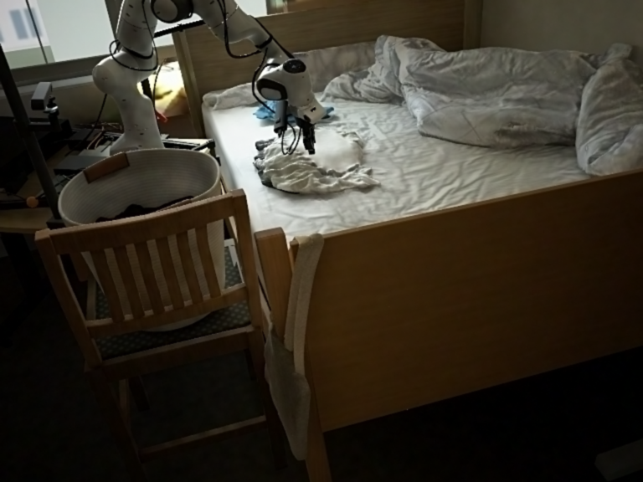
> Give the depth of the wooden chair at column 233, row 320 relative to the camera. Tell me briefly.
The camera is 1.73 m from the wooden chair at column 233, row 320.
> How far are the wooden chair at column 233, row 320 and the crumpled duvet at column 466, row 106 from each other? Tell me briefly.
~1.36 m
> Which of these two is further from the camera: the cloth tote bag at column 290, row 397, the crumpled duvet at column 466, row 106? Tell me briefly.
I think the crumpled duvet.
